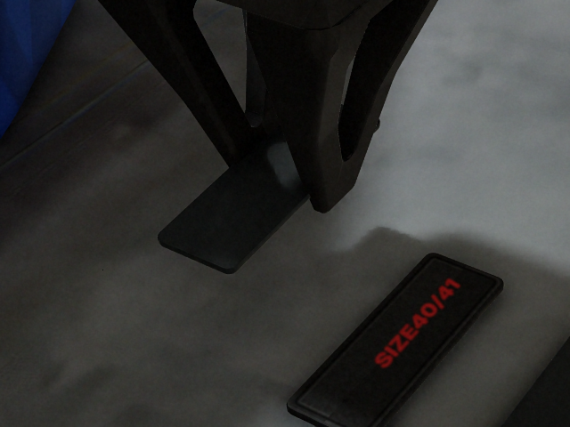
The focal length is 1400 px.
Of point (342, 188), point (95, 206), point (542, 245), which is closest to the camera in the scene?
point (342, 188)

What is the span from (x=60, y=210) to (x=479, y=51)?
0.489 ft

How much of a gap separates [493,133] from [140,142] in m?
0.107

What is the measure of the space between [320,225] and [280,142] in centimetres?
3.8

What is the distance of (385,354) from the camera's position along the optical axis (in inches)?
13.55

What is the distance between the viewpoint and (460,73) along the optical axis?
44.8 centimetres

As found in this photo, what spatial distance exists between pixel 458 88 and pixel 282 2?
0.549 ft

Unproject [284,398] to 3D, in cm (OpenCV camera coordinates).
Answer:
(0.0, 4.5, 33.9)

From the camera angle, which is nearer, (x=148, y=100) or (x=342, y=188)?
(x=342, y=188)

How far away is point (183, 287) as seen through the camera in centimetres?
37.3

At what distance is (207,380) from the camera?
0.345 meters

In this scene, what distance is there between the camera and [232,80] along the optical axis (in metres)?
0.452

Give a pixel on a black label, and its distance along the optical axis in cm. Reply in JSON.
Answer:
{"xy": [244, 205], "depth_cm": 34.4}

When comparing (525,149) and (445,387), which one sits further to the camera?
(525,149)

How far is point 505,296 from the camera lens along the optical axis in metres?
0.363

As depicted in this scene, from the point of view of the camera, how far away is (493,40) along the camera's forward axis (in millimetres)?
463

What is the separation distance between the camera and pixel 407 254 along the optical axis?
1.243ft

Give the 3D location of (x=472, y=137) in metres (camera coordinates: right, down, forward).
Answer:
(0.056, -0.023, 0.420)
